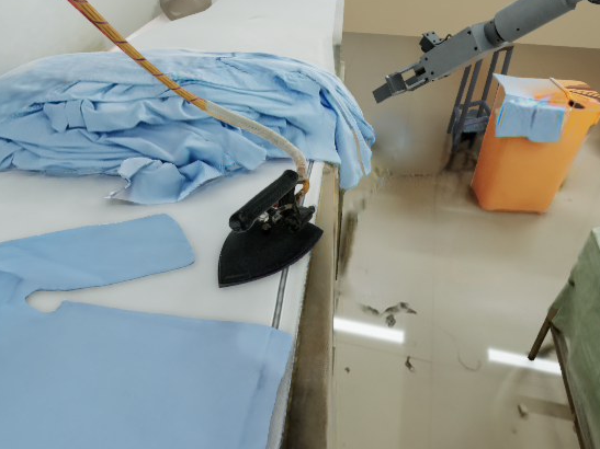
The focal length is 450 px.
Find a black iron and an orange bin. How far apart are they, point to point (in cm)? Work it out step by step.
Black iron: at (275, 243), depth ≈ 72.6 cm
Orange bin: at (536, 128), depth ≈ 198.2 cm
Offset across the image ≈ 113.5 cm
Depth offset = 198.2 − 72.6 = 125.6 cm
Total distance = √(offset across the image² + depth offset²) = √(113.5² + 125.6²) = 169.3 cm
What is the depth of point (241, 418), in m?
0.507
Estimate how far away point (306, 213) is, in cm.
77.2
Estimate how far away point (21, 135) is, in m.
0.902
